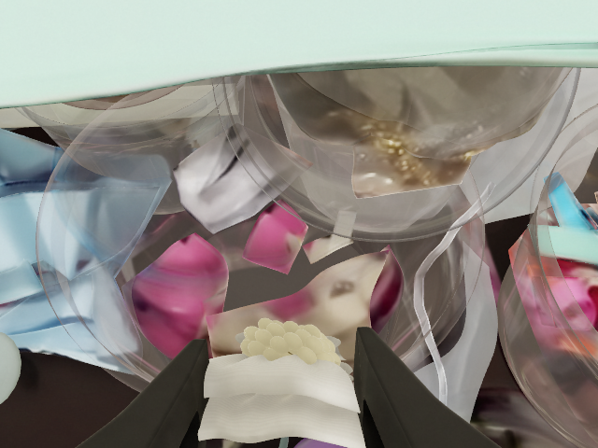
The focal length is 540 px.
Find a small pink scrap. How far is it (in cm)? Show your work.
Pixel: (281, 239)
Opposite edges: (253, 227), (299, 249)
Size in pixels = sqrt((299 - 253)^2 + (249 - 227)^2) = 51 px
Physical size ≈ 2.6 cm
Depth = focal length * physical size / size in pixels = 540 * 2.6 / 51 = 27.5 cm
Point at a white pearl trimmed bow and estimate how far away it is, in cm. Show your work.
Pixel: (319, 387)
Opposite edges: (204, 378), (353, 385)
Size in pixels = sqrt((353 - 204)^2 + (385 - 378)^2) = 149 px
Physical size ≈ 3.0 cm
Depth = focal length * physical size / size in pixels = 540 * 3.0 / 149 = 10.9 cm
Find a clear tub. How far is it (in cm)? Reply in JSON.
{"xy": [375, 209], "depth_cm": 20.2}
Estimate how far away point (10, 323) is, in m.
0.24
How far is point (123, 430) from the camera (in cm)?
7.6
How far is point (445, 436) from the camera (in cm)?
6.9
